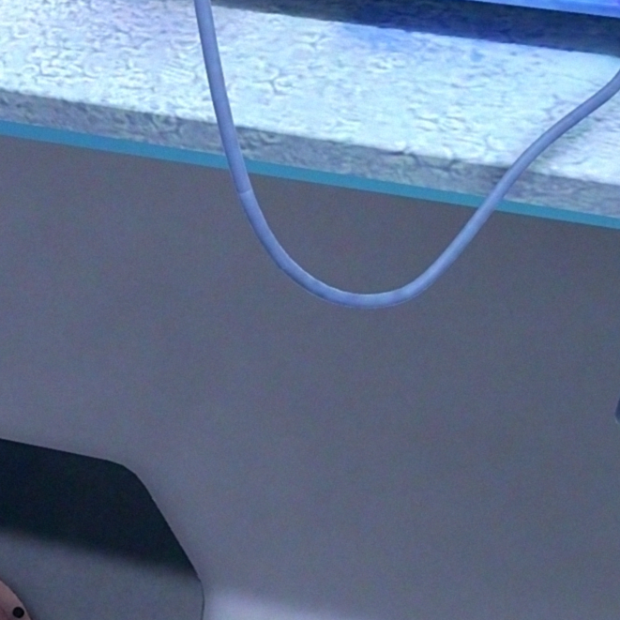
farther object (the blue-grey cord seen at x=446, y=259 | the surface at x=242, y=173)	blue-grey cord seen at x=446, y=259
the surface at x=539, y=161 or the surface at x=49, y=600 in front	surface at x=539, y=161
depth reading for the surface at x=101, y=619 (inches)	47.9
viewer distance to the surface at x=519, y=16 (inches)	23.3
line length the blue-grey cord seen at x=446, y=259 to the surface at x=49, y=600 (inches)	31.7
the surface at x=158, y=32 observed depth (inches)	24.0
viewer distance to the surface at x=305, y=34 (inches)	23.7
